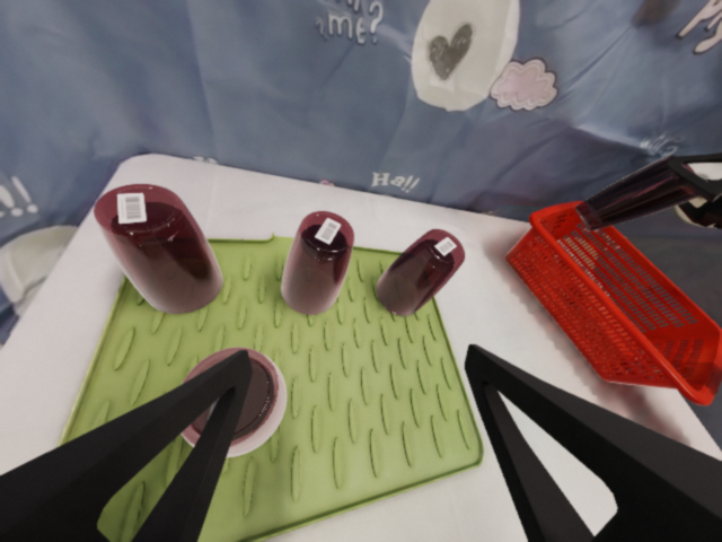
<question>which is nearer, the red basket near (570,306) or the purple drinking glass near (176,255)</question>
<answer>The purple drinking glass.</answer>
<question>Is the spot at pixel (89,395) nearer the camera than the spot at pixel (226,186), or is it the reverse?</question>
<answer>The spot at pixel (89,395).</answer>
<question>Kindly provide the distance between the purple drinking glass near (176,255) and the red basket near (570,306).</question>
<answer>~58.1 centimetres.</answer>
